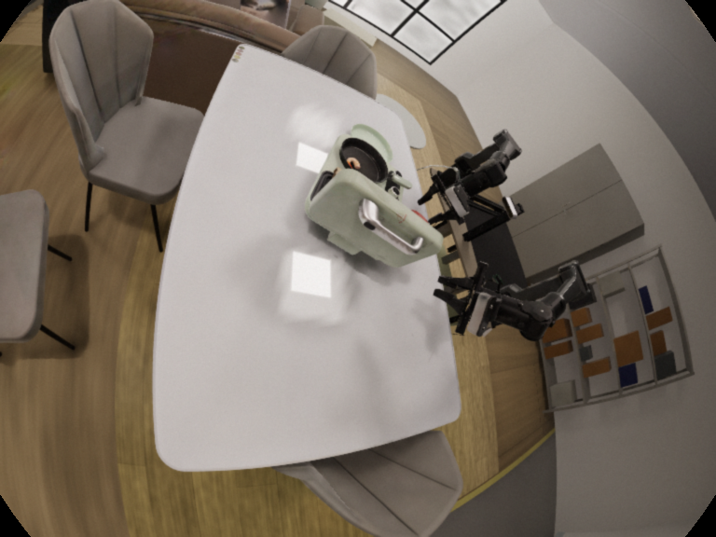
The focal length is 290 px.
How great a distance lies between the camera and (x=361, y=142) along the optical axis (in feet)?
2.676

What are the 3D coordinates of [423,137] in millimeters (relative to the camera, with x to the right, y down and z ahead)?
(425, -847, 1726)

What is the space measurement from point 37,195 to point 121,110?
440 mm

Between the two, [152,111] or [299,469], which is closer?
[299,469]

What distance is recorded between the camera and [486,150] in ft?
3.122

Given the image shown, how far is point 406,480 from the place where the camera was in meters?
0.543

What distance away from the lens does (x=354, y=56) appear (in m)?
1.062

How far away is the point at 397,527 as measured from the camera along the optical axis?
15.17 inches

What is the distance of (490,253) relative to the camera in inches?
51.35

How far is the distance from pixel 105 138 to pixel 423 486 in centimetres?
136.3

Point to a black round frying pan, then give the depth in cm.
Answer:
(359, 146), 83.0 cm

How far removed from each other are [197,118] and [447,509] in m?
1.414

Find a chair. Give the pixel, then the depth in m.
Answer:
(92, 88), 0.519 m

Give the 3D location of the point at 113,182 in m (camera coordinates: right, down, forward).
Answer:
(-0.760, -0.268, 0.654)

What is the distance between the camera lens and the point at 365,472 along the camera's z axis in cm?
59.3

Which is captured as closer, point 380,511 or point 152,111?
point 380,511

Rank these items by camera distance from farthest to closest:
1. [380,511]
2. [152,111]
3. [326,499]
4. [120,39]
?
1. [152,111]
2. [120,39]
3. [380,511]
4. [326,499]

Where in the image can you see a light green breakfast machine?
(356,229)

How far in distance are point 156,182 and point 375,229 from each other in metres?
0.738

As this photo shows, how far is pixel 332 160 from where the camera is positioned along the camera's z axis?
2.393 feet
